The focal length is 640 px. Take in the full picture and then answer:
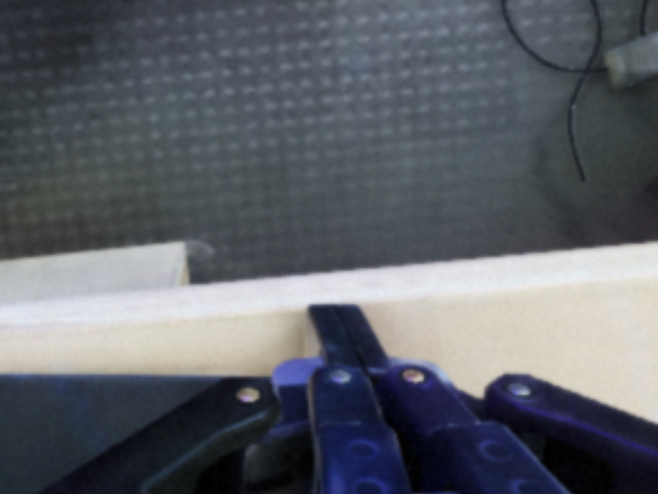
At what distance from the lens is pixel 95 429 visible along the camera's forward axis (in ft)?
0.543

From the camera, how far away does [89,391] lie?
162mm

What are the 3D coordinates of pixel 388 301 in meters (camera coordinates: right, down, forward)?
(0.014, 0.014, 0.173)

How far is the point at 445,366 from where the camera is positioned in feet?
0.590

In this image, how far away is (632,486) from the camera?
0.112 m

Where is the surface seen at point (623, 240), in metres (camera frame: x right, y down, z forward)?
(0.425, -0.009, 1.029)

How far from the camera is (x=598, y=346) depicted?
0.185 metres

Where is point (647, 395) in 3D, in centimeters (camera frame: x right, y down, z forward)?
(8.6, 4.1, 19.1)

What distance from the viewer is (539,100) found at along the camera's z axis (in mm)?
955

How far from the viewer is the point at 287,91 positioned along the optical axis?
0.895m

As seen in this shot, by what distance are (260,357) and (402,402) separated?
62 mm

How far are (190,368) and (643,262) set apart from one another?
126 mm

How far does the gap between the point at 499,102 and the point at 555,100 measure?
0.259 feet

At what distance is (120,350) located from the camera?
0.165 m

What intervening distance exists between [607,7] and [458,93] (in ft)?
0.728

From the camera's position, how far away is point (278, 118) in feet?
2.961
